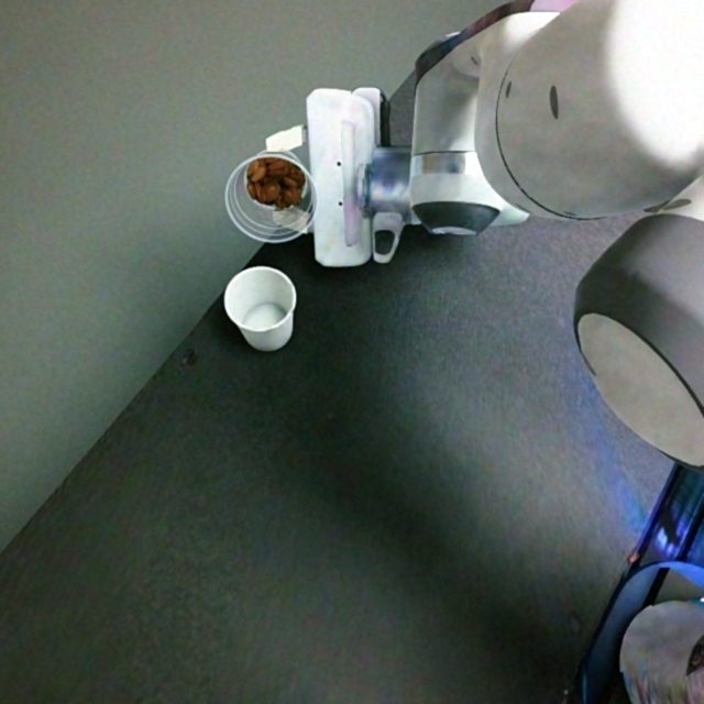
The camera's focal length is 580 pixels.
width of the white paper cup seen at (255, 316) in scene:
8.1 cm
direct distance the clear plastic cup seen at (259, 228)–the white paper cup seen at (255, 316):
13.7 cm
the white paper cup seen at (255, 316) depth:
75.8 cm
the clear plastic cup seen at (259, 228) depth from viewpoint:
66.1 cm
